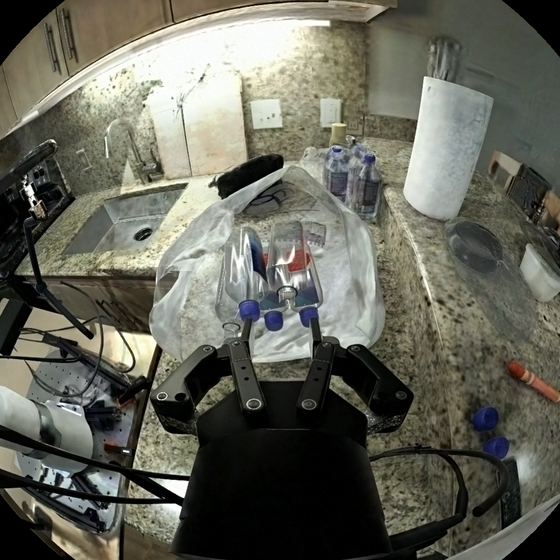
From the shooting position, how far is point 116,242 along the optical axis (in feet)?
3.100

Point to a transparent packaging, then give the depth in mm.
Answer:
(502, 301), 264 mm

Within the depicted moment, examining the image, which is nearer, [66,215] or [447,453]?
[447,453]

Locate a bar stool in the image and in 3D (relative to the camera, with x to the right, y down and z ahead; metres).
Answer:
(548, 202), at (0.871, -0.251, 0.415)

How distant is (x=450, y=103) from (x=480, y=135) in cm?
8.5

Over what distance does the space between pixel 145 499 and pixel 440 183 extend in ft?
1.884

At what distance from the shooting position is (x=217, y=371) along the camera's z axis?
0.490ft

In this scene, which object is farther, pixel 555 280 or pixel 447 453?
pixel 555 280

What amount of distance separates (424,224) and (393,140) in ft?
1.932

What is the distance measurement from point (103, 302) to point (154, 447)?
69.2cm

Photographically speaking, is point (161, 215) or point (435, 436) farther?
point (161, 215)

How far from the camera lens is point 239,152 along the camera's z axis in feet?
2.759

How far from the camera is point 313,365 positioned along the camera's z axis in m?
0.129

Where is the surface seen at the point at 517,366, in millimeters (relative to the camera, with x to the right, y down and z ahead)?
(326, 119, 207)

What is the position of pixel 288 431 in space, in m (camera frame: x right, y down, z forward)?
(0.002, 0.048, 0.068)

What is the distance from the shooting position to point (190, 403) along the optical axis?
106mm

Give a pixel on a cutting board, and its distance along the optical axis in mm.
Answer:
[204,112], 738 mm

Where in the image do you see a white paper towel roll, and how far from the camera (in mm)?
(462, 118), 271 mm

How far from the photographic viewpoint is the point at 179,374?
0.123 meters

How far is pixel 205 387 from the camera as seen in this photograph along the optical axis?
144 millimetres

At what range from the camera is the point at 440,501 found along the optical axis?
18.2 cm

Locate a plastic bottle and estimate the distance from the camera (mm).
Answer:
(240, 264), 383 mm

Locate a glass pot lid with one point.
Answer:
(552,254)
